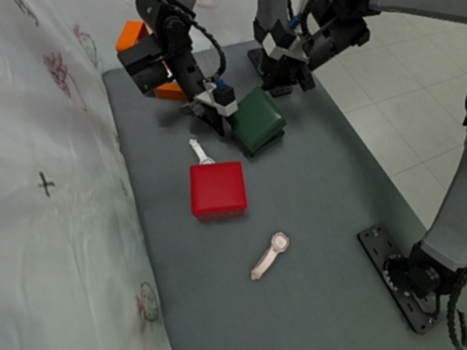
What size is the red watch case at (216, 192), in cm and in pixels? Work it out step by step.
Actual size ≈ 11.5 cm
Endpoints: (213, 163), (220, 219)
Apparent size = sqrt((220 - 213)^2 + (219 - 163)^2) = 56 px
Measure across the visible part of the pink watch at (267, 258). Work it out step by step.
Actual size ≈ 10.3 cm
Endpoints: (254, 279), (283, 235)
Apparent size = sqrt((283 - 254)^2 + (279 - 235)^2) = 53 px
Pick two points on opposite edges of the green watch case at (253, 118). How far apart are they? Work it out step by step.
Actual size ≈ 13.4 cm
Endpoints: (239, 102), (274, 144)
Apparent size = sqrt((274 - 239)^2 + (144 - 102)^2) = 55 px
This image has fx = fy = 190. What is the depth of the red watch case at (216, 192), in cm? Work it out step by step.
Depth = focal length * actual size / apparent size = 190 * 11.5 / 56 = 39.0 cm
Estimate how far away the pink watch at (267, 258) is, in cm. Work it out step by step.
Depth = focal length * actual size / apparent size = 190 * 10.3 / 53 = 36.9 cm
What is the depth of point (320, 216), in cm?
44.5
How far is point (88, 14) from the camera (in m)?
0.448
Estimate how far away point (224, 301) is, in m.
0.364
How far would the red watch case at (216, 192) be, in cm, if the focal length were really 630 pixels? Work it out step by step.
Depth = focal length * actual size / apparent size = 630 * 11.5 / 56 = 129.4 cm
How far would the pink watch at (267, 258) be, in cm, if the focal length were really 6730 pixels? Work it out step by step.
Depth = focal length * actual size / apparent size = 6730 * 10.3 / 53 = 1307.9 cm
